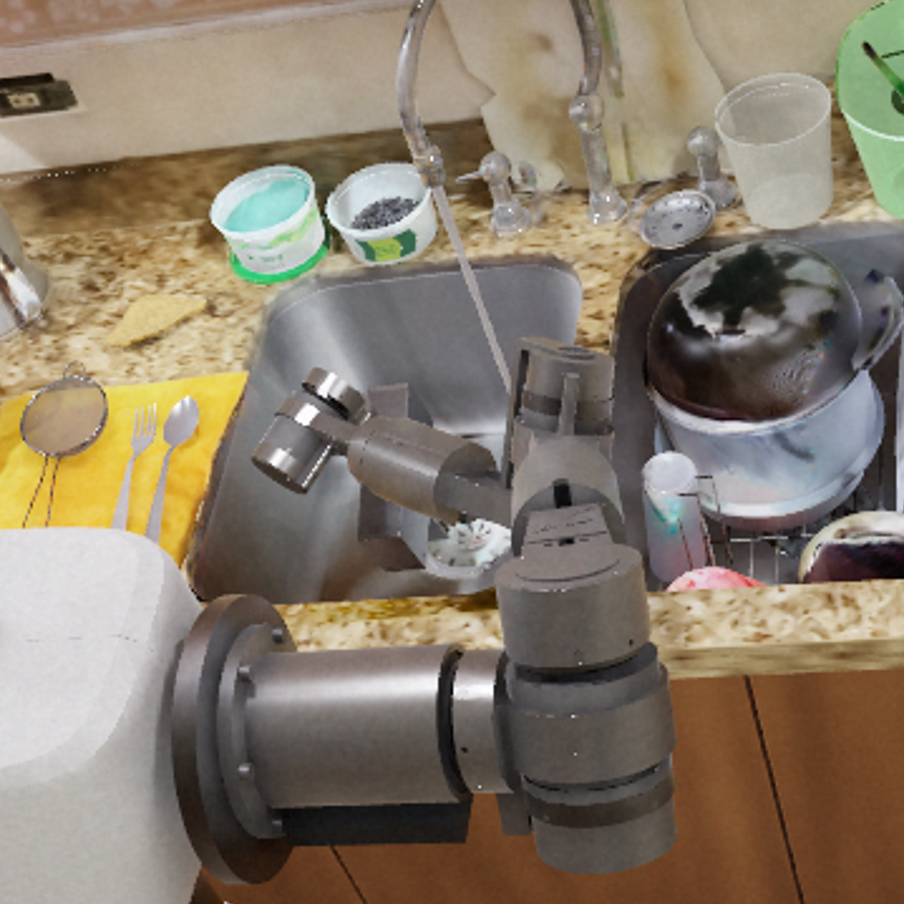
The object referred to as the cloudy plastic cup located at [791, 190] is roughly 15 cm long.
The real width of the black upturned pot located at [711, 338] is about 20 cm.
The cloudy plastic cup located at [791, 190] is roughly 10 cm across.
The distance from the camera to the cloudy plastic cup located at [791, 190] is 175 cm.
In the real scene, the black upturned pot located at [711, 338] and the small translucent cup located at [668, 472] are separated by 13 cm, point to point.
